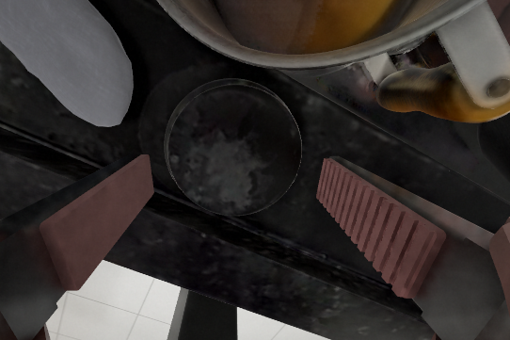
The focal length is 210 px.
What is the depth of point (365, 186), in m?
0.066
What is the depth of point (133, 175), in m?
0.080
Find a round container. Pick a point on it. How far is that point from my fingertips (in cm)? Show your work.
Where the fingertips would meet: pixel (235, 167), depth ≈ 11.0 cm
Round container: pixel (210, 164), depth ≈ 11.1 cm
Forward = object depth − fingertip depth = 11.1 − 11.0 = 0.1 cm
Right of the fingertips ≈ -1.3 cm
Down from the fingertips ≈ -0.2 cm
Total distance = √(forward² + right² + down²) = √(0.1² + (-1.3)² + (-0.2)²) = 1.3 cm
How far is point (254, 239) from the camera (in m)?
0.145
